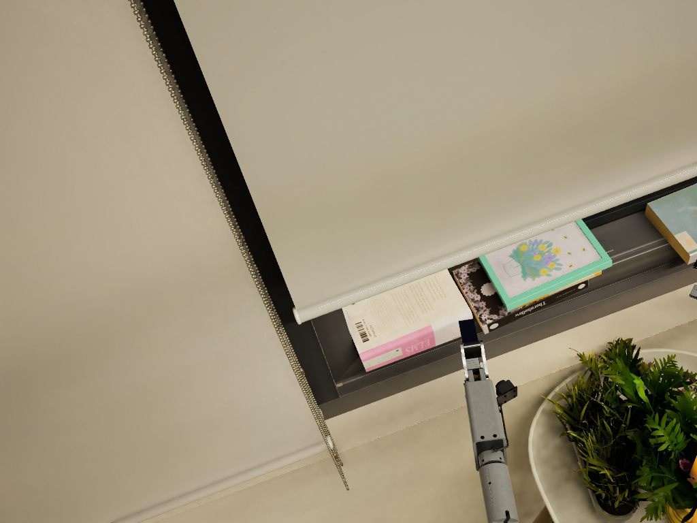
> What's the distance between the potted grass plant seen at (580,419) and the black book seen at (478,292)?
0.269 m
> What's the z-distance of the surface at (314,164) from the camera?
0.779 m
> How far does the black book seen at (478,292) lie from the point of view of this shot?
1.300 m
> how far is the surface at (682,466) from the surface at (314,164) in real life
0.783 m
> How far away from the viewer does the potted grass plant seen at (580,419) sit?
1.250 m
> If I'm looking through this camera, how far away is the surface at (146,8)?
0.715 m
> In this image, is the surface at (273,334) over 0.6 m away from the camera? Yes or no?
yes
